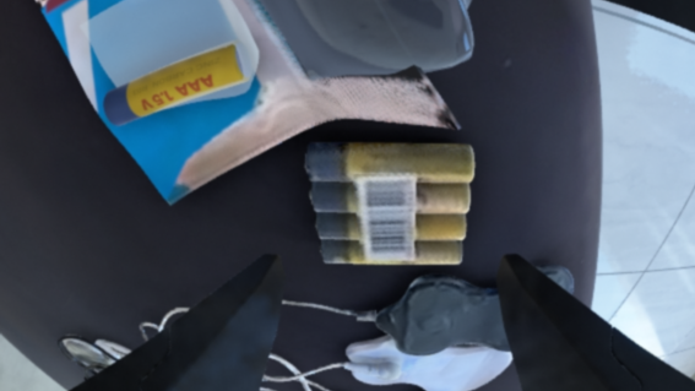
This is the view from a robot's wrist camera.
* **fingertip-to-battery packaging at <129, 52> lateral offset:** Left 2.6 in.
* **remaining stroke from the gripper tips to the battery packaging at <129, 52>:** 0.6 in.
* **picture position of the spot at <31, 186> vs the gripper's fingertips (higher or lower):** Higher.
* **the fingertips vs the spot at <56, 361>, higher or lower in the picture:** Higher.
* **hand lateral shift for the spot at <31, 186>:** Left 6.2 in.
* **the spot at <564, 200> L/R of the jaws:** Right.
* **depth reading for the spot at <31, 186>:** 4.2 in.
